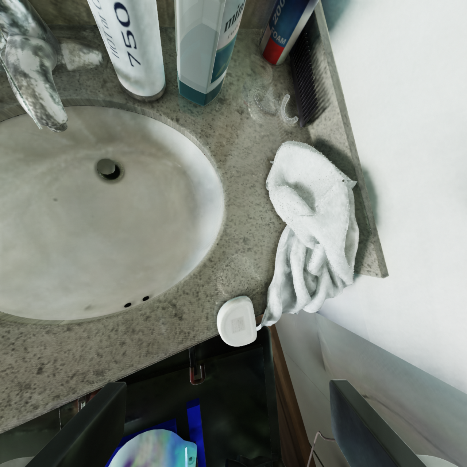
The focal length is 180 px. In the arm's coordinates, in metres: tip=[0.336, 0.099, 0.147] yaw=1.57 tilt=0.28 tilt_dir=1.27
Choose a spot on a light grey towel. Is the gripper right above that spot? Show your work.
Light grey towel: at (314, 275)
Where the gripper would land: (196, 278)
Error right in the picture ≈ 0.247 m
Error up in the picture ≈ -0.006 m
Picture right, in the arm's axes = (cos(yaw), sin(yaw)) = (cos(1.57), sin(1.57)) = (0.001, 1.000)
Picture up, in the arm's axes = (-sin(yaw), cos(yaw)) = (-1.000, 0.001)
Move = error right · picture right + error up · picture up = 0.247 · (0.001, 1.000) + (-0.006) · (-1.000, 0.001) = (0.006, 0.247) m
New position = tip + move = (0.336, 0.099) + (0.006, 0.247) = (0.342, 0.346) m
Length of the move = √(0.006² + 0.247²) = 0.247 m
Lined up (within 0.02 m)? 0.247 ≥ 0.02, so no
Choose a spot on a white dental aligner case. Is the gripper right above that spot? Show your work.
White dental aligner case: at (239, 319)
Where the gripper would land: (196, 278)
Error right in the picture ≈ 0.071 m
Error up in the picture ≈ -0.067 m
Picture right, in the arm's axes = (cos(yaw), sin(yaw)) = (cos(1.57), sin(1.57)) = (0.001, 1.000)
Picture up, in the arm's axes = (-sin(yaw), cos(yaw)) = (-1.000, 0.001)
Move = error right · picture right + error up · picture up = 0.071 · (0.001, 1.000) + (-0.067) · (-1.000, 0.001) = (0.067, 0.071) m
New position = tip + move = (0.336, 0.099) + (0.067, 0.071) = (0.403, 0.170) m
Length of the move = √(0.067² + 0.071²) = 0.098 m
Lined up (within 0.02 m)? 0.098 ≥ 0.02, so no
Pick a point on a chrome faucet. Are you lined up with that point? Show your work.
Chrome faucet: at (37, 66)
Where the gripper would land: (196, 278)
Error right in the picture ≈ -0.189 m
Error up in the picture ≈ 0.271 m
Picture right, in the arm's axes = (cos(yaw), sin(yaw)) = (cos(1.57), sin(1.57)) = (0.001, 1.000)
Picture up, in the arm's axes = (-sin(yaw), cos(yaw)) = (-1.000, 0.001)
Move = error right · picture right + error up · picture up = -0.189 · (0.001, 1.000) + 0.271 · (-1.000, 0.001) = (-0.271, -0.189) m
New position = tip + move = (0.336, 0.099) + (-0.271, -0.189) = (0.065, -0.090) m
Length of the move = √((-0.271)² + (-0.189)²) = 0.330 m
Lined up (within 0.02 m)? 0.330 ≥ 0.02, so no
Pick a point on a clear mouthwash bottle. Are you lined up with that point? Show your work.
Clear mouthwash bottle: at (220, 22)
Where the gripper would land: (196, 278)
Error right in the picture ≈ 0.014 m
Error up in the picture ≈ 0.319 m
Picture right, in the arm's axes = (cos(yaw), sin(yaw)) = (cos(1.57), sin(1.57)) = (0.001, 1.000)
Picture up, in the arm's axes = (-sin(yaw), cos(yaw)) = (-1.000, 0.001)
Move = error right · picture right + error up · picture up = 0.014 · (0.001, 1.000) + 0.319 · (-1.000, 0.001) = (-0.319, 0.014) m
New position = tip + move = (0.336, 0.099) + (-0.319, 0.014) = (0.017, 0.113) m
Length of the move = √((-0.319)² + 0.014²) = 0.319 m
Lined up (within 0.02 m)? 0.319 ≥ 0.02, so no
